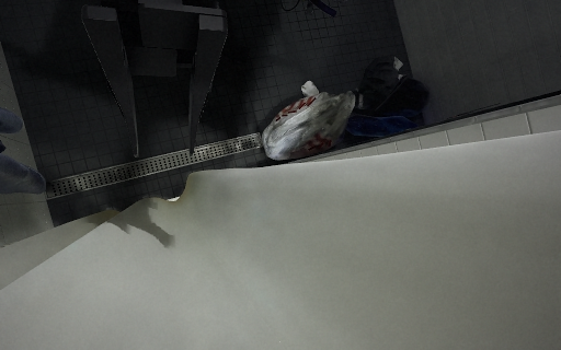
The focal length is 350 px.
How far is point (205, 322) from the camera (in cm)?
25.4
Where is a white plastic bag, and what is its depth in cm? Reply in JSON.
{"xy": [293, 131], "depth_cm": 141.4}
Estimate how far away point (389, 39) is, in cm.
194.6
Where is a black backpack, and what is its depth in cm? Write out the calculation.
Position in the image: (411, 97)
Opposite edges: (391, 93), (420, 112)
Size in pixels = √((420 - 391)² + (112 - 93)²) = 35 px
True size ≈ 18.9 cm
Depth = focal length · true size / size in pixels = 350 · 18.9 / 35 = 189.0 cm
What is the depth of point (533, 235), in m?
0.099
